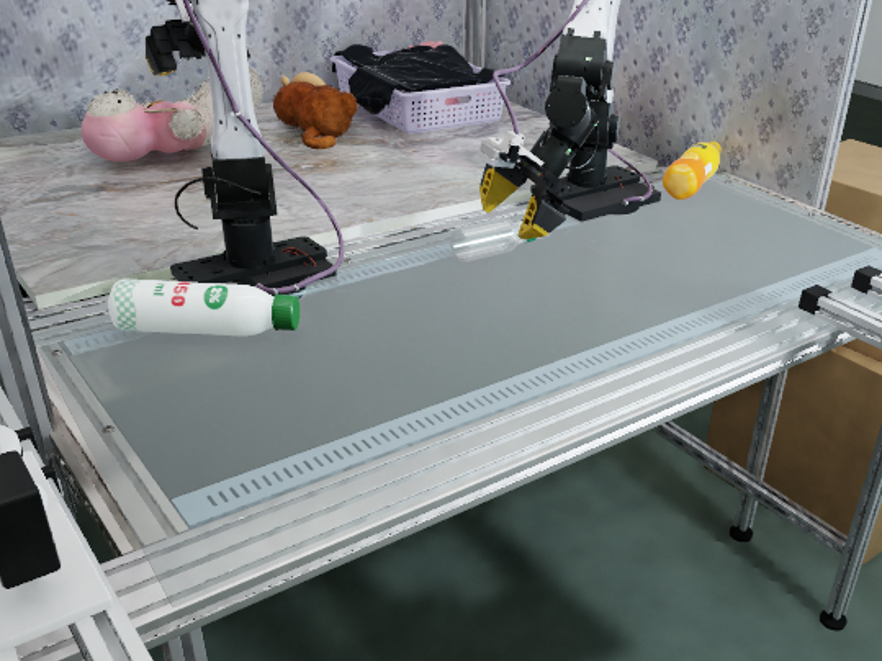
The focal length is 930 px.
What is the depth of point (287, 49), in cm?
197.6
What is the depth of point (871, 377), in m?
1.820
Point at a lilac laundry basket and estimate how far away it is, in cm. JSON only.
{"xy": [485, 89], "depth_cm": 189.5}
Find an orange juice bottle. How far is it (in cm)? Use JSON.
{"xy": [675, 179], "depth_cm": 158.0}
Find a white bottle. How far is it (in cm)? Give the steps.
Location: (171, 305)
Endpoints: (108, 304), (271, 311)
Size in the image = √((271 − 108)² + (311 − 304)²) = 163 px
Actual size ≈ 18.7 cm
Distance from the camera = focal length × actual size / size in the image = 930 × 18.7 / 163 = 106.7 cm
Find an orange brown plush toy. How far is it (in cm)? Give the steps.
Location: (308, 97)
Endpoints: (276, 93), (347, 129)
Size in the image = √((347 − 276)² + (129 − 93)²) = 80 px
Actual size ≈ 16.2 cm
Distance from the camera = focal length × actual size / size in the image = 930 × 16.2 / 80 = 188.3 cm
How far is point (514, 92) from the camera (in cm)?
219.7
